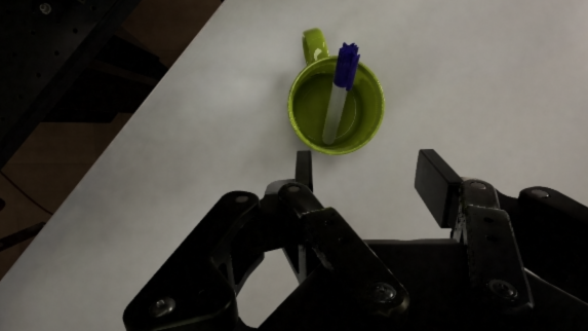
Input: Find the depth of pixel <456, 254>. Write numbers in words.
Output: nine centimetres
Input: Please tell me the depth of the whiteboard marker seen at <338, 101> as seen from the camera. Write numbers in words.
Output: thirty-one centimetres
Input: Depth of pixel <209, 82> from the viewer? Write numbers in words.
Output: thirty-eight centimetres
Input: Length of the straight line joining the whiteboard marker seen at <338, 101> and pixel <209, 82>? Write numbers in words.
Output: sixteen centimetres
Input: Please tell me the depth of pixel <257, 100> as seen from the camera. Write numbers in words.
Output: thirty-eight centimetres
